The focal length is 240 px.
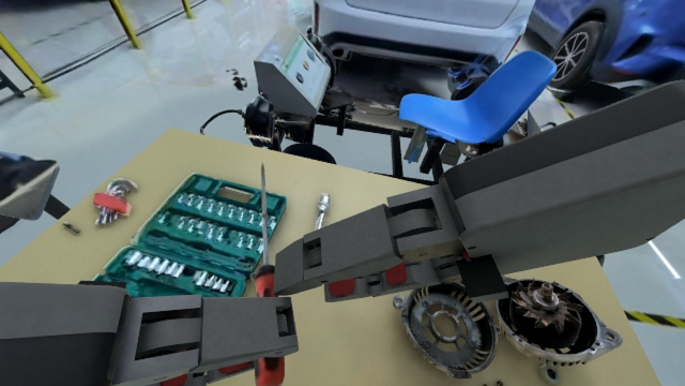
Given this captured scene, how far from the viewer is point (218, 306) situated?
15.4cm

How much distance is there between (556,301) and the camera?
0.382 meters

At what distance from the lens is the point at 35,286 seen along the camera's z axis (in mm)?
95

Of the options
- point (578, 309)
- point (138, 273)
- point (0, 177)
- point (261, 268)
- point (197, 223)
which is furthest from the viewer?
point (0, 177)

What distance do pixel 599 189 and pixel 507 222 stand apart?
0.036 m

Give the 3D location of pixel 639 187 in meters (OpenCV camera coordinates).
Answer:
(0.118, -0.002, 0.096)

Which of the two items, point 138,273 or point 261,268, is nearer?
point 261,268

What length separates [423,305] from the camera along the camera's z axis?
44.7 centimetres

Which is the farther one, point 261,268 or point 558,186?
point 261,268

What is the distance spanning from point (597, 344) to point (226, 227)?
0.667 metres

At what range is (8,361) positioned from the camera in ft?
0.268

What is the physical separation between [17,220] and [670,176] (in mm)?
2191

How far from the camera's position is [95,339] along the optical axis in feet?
0.329

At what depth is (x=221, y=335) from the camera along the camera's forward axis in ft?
0.477

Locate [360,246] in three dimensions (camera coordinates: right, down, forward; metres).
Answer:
(0.012, 0.035, 0.160)

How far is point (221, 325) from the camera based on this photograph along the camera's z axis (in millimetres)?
148

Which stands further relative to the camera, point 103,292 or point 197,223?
point 197,223

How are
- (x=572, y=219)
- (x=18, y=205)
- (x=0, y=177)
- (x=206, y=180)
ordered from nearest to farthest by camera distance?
(x=572, y=219) → (x=206, y=180) → (x=18, y=205) → (x=0, y=177)

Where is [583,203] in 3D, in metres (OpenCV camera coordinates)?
(0.104, 0.004, 0.104)

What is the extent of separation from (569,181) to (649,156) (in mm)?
26

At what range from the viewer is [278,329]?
0.606 ft

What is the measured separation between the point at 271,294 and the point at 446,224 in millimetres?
204

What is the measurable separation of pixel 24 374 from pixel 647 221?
28.5cm
